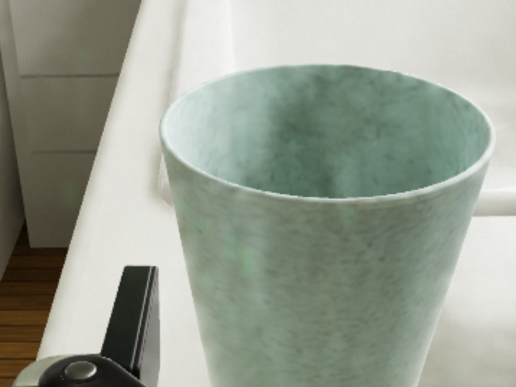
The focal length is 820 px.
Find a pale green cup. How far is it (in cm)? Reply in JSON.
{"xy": [333, 166], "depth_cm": 27.0}
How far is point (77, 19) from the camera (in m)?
1.760
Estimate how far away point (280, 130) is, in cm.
26.7
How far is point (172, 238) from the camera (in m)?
0.416
